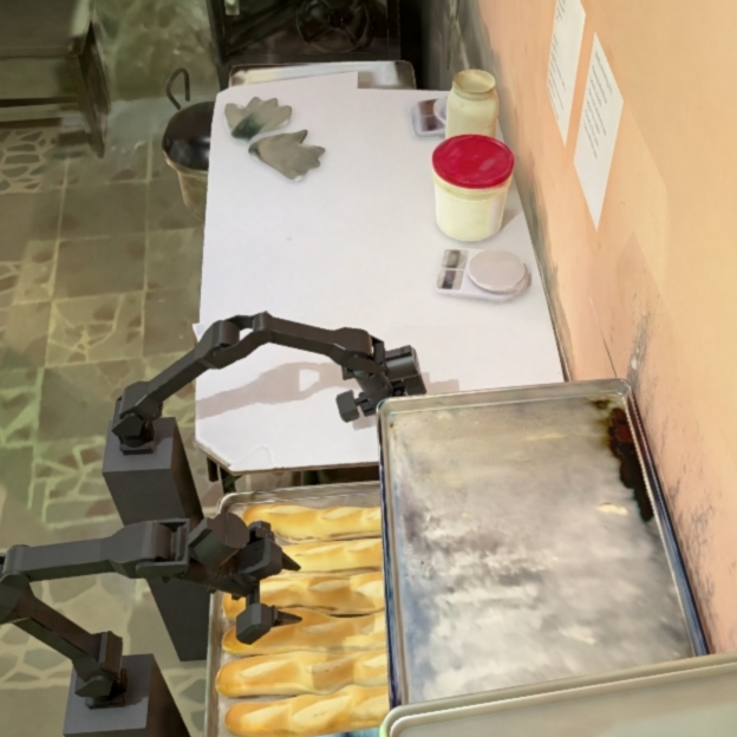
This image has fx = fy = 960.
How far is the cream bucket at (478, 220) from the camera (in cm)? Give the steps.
Real size ~ 17.3 cm
Edge pixels: (435, 204), (504, 208)
Size in the image = sqrt((504 - 435)**2 + (208 - 204)**2) = 69 px
Depth = focal length * real size / size in the image = 960 * 17.3 / 69 = 240.7 cm
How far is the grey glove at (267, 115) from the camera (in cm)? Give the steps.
Real size ~ 19.8 cm
Edge pixels: (225, 126), (291, 110)
Size in the image = sqrt((291 - 225)**2 + (126 - 110)**2) = 68 px
Depth = focal length * real size / size in the image = 960 * 19.8 / 68 = 279.5 cm
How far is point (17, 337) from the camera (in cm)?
344.5
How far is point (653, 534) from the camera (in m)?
1.543
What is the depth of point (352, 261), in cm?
239.3
